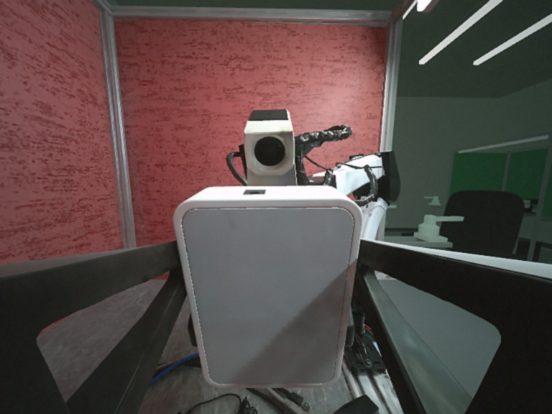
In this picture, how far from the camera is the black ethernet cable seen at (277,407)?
29.1 centimeters.
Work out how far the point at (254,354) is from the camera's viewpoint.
8.5 centimeters.
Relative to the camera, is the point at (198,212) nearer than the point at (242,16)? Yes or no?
Yes.
